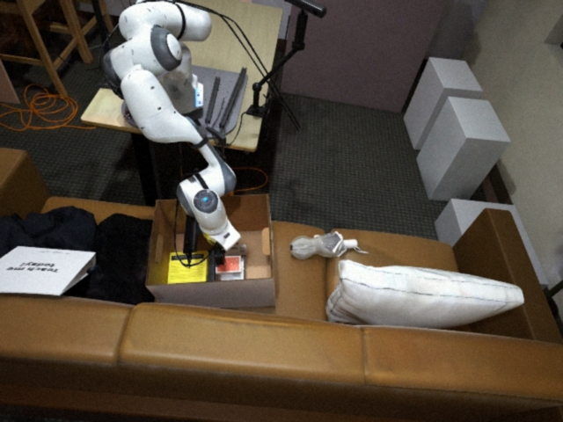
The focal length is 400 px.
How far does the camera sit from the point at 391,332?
40.49 inches

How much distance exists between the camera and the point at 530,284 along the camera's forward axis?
54.24 inches

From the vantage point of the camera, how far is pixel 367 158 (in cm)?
273.3

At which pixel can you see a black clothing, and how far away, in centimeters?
(119, 232), 143.4 centimeters

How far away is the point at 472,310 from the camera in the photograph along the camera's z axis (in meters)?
1.20

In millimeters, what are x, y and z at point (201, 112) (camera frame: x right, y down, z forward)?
(-327, -399, 1617)

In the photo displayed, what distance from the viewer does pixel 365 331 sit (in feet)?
3.37

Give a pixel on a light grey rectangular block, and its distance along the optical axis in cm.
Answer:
(452,140), 230.5 cm

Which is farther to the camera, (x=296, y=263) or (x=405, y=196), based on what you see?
(x=405, y=196)

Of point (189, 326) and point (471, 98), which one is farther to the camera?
point (471, 98)

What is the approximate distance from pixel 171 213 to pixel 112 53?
22.68 inches

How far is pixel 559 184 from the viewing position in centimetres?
210.7

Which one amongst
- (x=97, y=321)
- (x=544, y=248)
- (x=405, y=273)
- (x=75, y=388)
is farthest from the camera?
(x=544, y=248)

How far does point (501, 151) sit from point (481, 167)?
14.0cm

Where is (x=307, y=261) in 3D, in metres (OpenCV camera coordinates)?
(0.104, 0.203, 1.600)

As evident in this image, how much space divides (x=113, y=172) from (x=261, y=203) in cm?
135.7

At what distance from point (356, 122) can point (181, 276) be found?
2.00m

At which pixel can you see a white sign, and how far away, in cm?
(31, 277), 104.5 cm

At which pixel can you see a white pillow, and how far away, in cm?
(361, 285), 116.1 cm

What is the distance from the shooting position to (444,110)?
2.43m

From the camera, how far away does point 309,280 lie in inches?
61.33
